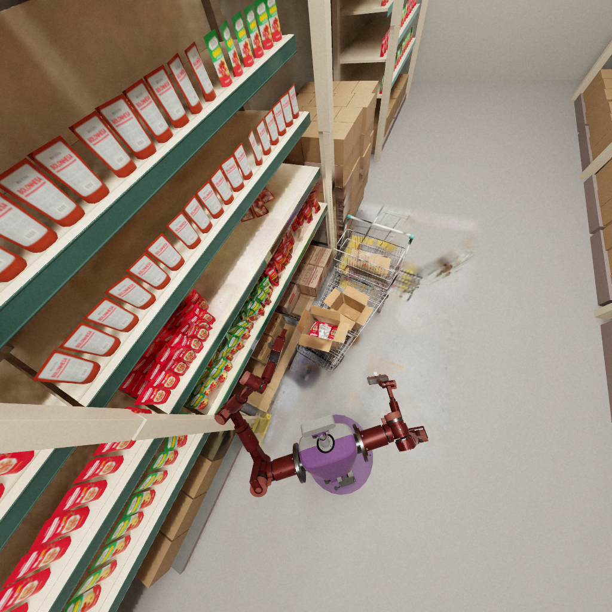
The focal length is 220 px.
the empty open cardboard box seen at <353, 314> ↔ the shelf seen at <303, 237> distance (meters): 0.93
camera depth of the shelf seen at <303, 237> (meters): 2.19
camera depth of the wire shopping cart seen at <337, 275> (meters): 2.50
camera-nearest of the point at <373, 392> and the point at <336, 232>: point at <373, 392>
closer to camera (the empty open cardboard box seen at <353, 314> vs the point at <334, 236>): empty open cardboard box seen at <353, 314>
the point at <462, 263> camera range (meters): 2.79
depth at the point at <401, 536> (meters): 1.75
